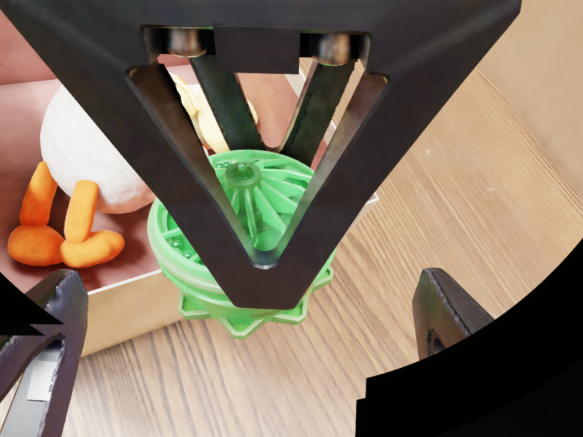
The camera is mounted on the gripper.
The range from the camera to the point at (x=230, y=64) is 7 centimeters.
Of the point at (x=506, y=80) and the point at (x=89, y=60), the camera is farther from the point at (x=506, y=80).
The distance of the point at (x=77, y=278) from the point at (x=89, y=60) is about 6 centimeters.
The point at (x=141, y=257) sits 29 centimeters from the camera.
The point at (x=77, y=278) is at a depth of 11 centimeters.
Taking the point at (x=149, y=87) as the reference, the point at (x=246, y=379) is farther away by 20 centimeters.
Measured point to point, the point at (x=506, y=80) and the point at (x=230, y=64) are 50 centimeters apart.
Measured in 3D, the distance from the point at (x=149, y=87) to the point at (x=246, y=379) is 23 centimeters.
